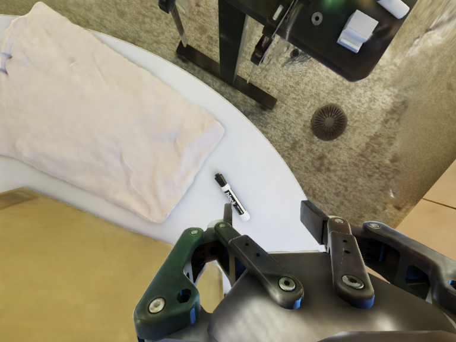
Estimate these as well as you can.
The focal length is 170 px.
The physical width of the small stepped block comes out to 1.8 inches.
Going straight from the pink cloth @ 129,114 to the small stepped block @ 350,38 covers 16.7 inches.
